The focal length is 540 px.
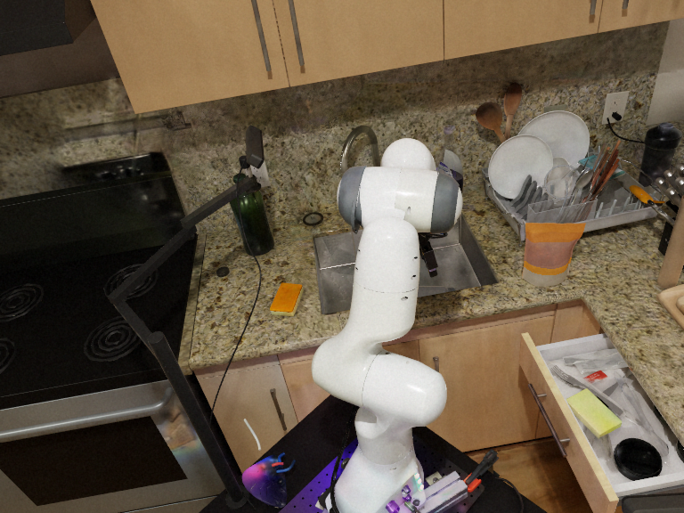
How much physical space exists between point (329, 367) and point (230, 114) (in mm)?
1022

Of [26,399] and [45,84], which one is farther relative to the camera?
[45,84]

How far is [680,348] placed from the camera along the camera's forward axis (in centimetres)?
128.7

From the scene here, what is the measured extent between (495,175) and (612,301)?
54.0cm

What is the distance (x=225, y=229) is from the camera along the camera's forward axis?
194.0 cm

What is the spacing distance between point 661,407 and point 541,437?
2.764ft

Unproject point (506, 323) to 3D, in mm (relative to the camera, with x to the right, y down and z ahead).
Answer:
(477, 195, 1566)

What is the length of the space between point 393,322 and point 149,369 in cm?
85.0

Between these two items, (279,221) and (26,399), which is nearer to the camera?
(26,399)

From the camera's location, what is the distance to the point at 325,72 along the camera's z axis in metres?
1.337

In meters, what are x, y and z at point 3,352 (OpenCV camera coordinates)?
(-0.990, 0.280, 1.575)

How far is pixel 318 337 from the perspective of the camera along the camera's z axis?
147.3cm

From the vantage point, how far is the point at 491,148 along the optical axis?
6.119ft

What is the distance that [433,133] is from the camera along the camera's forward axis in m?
1.804

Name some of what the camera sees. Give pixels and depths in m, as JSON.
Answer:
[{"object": "white plate", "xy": [539, 158], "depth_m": 1.728}]

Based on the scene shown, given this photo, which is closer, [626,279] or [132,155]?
[626,279]

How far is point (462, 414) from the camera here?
181.6 cm

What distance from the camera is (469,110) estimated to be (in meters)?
1.770
